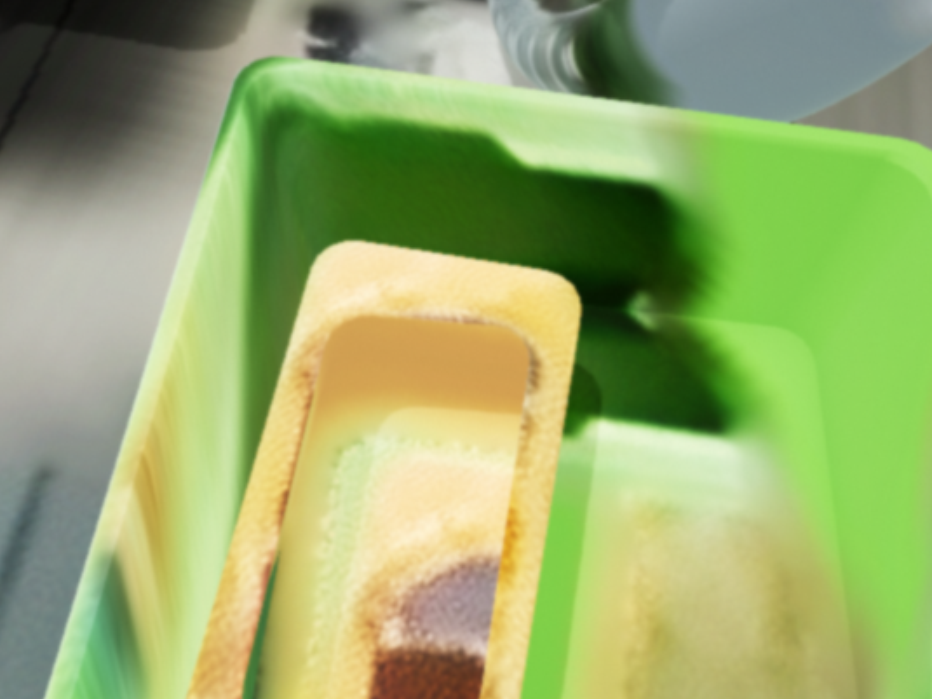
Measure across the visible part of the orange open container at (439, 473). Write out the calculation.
Real size ≈ 9.3 cm
Edge pixels: (235, 527), (539, 576)
Size in pixels = sqrt((539 - 235)^2 + (576 - 527)^2) = 308 px
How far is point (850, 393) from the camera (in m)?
0.375
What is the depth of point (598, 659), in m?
0.342
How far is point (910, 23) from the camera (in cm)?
31.3
